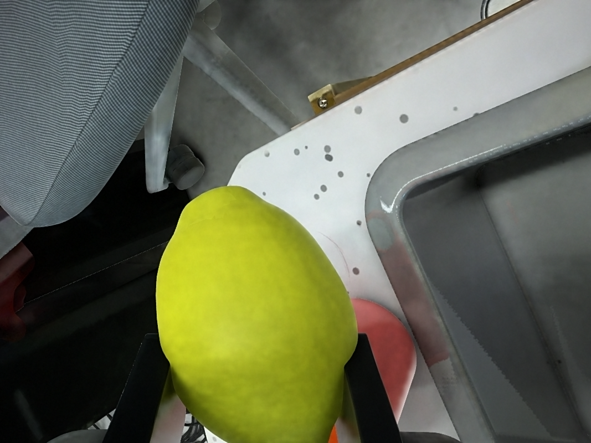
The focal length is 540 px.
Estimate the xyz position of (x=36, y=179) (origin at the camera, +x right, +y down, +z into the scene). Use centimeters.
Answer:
(-23.6, -3.9, 48.5)

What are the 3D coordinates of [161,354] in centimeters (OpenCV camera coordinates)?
(-2.5, 2.5, 10.2)

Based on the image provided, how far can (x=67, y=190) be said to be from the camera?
0.48m

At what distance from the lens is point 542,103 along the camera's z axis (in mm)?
166

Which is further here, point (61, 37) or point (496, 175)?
point (61, 37)

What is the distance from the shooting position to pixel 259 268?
9.6 cm

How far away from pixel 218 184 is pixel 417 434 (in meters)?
0.94

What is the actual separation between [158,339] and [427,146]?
0.12 metres

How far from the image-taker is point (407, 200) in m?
0.20

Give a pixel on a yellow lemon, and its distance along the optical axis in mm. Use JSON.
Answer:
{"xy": [243, 314], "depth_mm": 93}

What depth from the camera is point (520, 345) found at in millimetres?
241

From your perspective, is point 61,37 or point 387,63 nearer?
point 61,37

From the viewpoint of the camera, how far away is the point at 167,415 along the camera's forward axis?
0.317 feet

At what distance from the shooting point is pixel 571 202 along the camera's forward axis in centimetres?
23.3

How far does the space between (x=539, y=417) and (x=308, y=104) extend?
26.68 inches

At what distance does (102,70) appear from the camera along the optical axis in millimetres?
399

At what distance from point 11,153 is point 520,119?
0.47m

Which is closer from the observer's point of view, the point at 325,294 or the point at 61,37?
the point at 325,294
